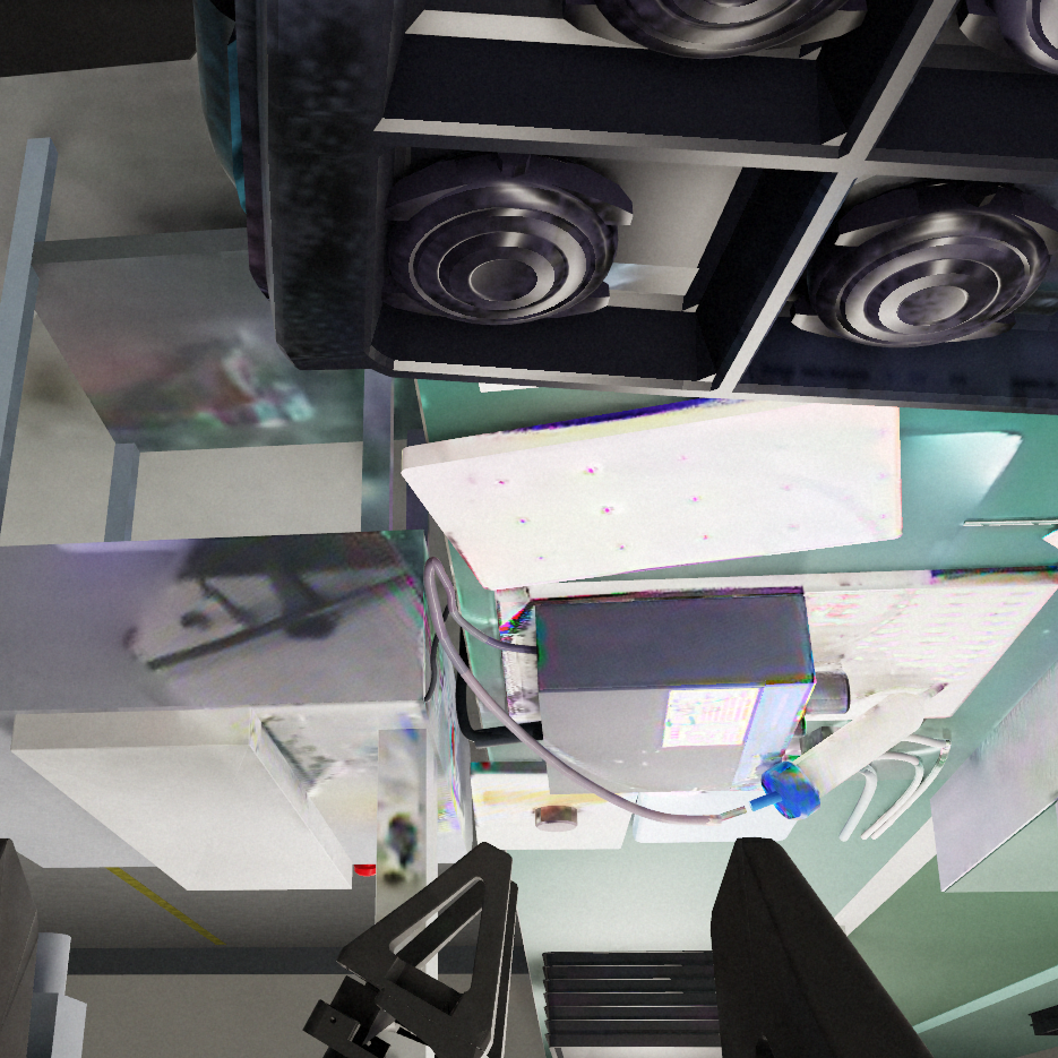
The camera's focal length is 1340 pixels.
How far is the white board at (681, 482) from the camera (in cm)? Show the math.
Physical span ≈ 23.3 cm
Endpoints: (431, 515), (900, 455)
Span in pixels = √((900 − 431)² + (515 − 455)²) = 473 px
Depth = focal length × physical span / span in pixels = 1340 × 23.3 / 473 = 66.0 cm
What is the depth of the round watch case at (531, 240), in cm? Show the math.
Physical span ≈ 3.9 cm
Endpoints: (387, 232), (617, 245)
Span in pixels = √((617 − 387)² + (245 − 232)²) = 230 px
Depth = focal length × physical span / span in pixels = 1340 × 3.9 / 230 = 22.7 cm
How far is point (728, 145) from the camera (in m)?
0.194
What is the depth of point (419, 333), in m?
0.248
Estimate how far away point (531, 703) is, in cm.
98.9
